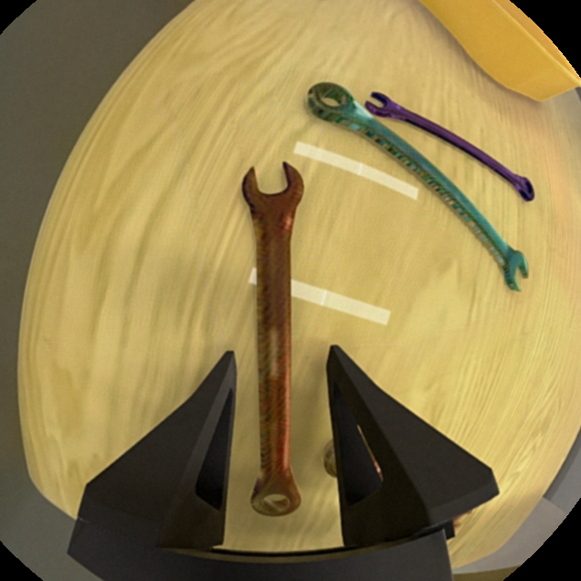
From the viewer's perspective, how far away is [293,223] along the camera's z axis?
0.107 m

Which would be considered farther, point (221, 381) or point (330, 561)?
point (221, 381)

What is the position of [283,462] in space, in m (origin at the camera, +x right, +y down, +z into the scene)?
(-0.002, 0.084, 0.105)

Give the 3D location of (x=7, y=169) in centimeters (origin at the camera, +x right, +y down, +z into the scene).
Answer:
(-14.8, -6.5, 6.3)

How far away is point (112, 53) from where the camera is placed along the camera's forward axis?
9.3 centimetres

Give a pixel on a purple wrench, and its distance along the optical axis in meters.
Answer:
[522, 184], 0.119 meters

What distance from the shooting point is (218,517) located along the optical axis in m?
0.060

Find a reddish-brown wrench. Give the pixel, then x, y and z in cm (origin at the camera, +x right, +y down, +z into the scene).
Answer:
[273, 332], at (-0.7, 1.7, 10.5)

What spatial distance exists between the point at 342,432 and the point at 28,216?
0.700ft

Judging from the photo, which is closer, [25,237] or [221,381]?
[221,381]

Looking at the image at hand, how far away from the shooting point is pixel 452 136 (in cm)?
11.5

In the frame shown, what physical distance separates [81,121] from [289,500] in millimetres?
270

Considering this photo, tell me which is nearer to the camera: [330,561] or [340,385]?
[330,561]

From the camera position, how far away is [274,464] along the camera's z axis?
105 mm

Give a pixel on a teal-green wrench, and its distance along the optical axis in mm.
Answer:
(506, 258), 117 mm

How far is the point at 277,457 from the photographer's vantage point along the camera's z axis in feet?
0.344

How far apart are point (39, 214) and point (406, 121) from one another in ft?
0.787

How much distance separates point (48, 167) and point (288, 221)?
0.163 metres

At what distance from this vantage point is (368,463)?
0.076 metres

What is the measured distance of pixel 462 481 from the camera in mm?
32
